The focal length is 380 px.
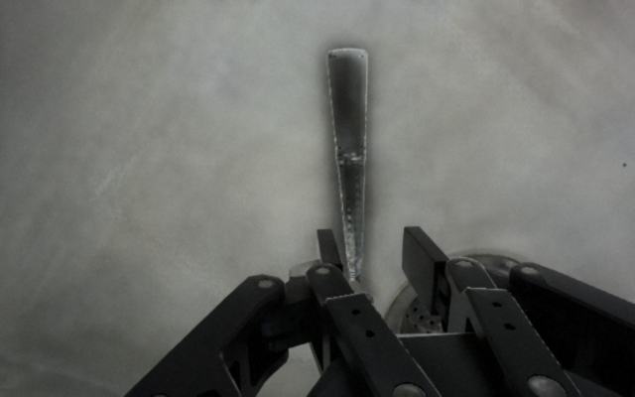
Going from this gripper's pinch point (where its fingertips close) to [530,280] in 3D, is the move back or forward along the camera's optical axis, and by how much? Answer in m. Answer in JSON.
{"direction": "back", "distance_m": 0.055}

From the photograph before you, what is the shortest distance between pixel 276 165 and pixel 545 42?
0.149 meters

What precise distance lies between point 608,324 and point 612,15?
0.493 ft

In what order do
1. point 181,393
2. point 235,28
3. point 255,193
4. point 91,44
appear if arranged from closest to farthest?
1. point 181,393
2. point 91,44
3. point 235,28
4. point 255,193

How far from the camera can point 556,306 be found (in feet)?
0.390

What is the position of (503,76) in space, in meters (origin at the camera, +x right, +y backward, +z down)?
(0.097, -0.196, -0.063)

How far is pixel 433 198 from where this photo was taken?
0.694 ft

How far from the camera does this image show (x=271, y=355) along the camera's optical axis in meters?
0.116

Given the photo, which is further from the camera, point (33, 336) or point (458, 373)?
point (33, 336)

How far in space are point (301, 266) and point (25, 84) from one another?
11.5cm

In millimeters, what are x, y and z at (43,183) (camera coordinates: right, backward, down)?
(-123, -169, -7)

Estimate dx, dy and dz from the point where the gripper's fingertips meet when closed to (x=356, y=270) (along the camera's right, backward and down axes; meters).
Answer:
(0.000, -0.039, 0.017)

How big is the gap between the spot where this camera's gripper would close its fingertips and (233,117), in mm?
92

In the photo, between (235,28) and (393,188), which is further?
(393,188)

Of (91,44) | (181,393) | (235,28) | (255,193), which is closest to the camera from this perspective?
(181,393)

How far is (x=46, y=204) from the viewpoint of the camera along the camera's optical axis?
176 millimetres

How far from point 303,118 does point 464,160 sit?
9.2 centimetres

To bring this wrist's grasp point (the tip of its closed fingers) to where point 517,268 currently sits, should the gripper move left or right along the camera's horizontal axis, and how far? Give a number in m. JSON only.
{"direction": "right", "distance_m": 0.042}

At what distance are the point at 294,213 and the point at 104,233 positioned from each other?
10.0cm

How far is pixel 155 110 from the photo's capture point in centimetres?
18.0

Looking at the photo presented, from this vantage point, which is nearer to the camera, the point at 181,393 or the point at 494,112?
the point at 181,393

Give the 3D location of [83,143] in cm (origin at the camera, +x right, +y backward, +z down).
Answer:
(-10.6, -17.0, -2.5)

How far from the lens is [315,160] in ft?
0.652

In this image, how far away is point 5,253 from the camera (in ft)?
0.581

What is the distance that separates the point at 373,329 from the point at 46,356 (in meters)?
0.215

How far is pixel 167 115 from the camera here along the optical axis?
18.3 cm

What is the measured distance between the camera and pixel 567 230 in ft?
0.742
